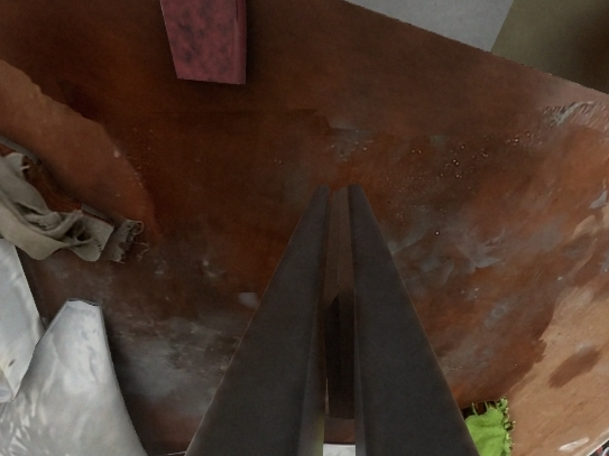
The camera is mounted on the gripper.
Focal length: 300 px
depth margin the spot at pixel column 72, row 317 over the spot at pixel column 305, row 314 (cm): 27.0
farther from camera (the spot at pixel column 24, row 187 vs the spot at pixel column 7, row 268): spot at pixel column 7, row 268
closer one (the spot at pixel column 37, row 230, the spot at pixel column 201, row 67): spot at pixel column 201, row 67
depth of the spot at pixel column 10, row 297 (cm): 28.0
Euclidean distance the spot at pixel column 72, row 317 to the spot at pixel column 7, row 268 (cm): 6.3
